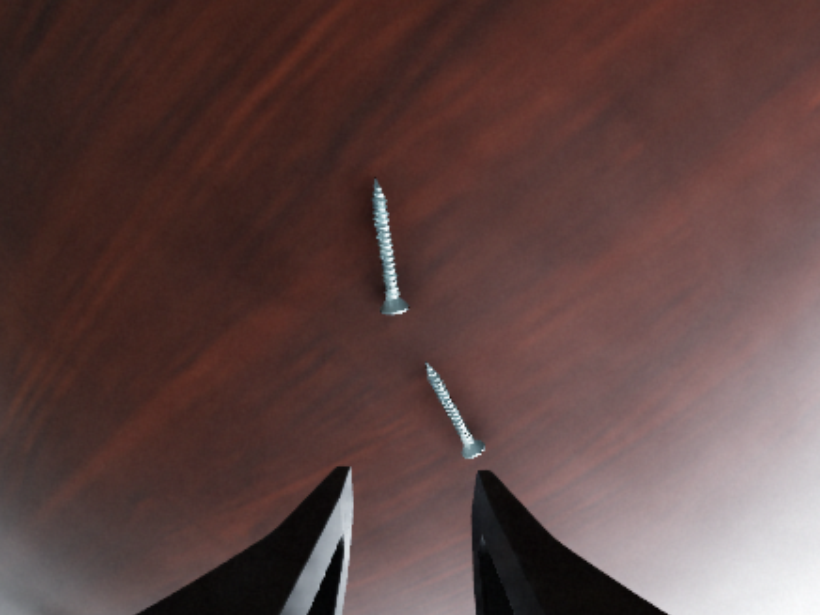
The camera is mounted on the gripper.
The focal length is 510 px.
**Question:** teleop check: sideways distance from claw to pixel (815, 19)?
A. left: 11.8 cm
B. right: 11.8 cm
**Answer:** B

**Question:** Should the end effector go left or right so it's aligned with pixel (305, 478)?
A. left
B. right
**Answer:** A

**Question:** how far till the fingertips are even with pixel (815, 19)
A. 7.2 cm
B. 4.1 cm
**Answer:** B

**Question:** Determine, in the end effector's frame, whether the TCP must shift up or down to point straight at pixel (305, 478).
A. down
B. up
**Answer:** A

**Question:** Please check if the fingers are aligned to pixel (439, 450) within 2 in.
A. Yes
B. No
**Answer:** A

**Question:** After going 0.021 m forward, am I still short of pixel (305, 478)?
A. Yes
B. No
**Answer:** A

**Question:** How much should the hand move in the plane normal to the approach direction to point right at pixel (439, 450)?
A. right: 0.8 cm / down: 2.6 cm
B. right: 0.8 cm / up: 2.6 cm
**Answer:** A

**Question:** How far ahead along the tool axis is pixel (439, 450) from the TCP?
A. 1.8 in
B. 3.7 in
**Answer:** A

